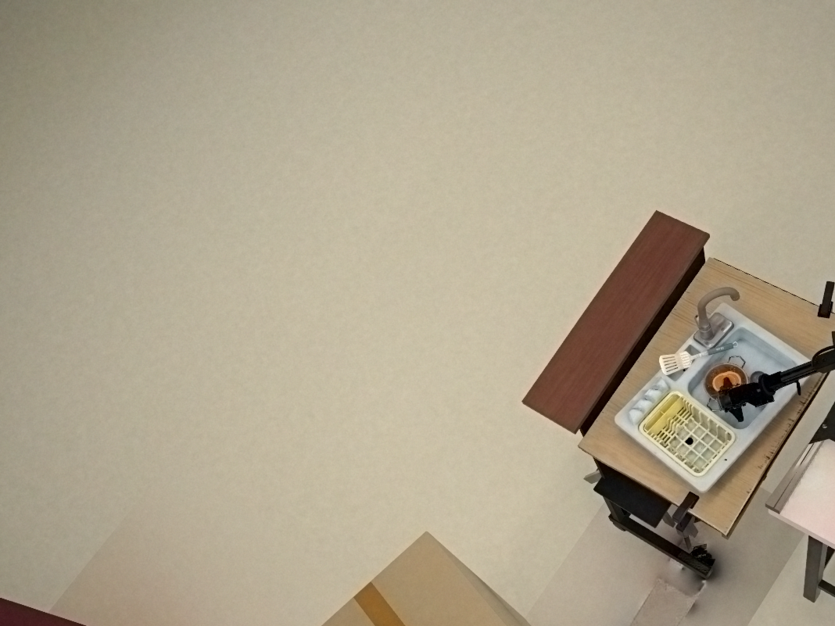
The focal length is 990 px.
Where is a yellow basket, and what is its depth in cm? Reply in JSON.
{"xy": [654, 427], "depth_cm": 224.0}
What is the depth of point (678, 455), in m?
2.20
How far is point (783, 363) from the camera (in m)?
2.27
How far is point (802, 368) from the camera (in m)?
1.96
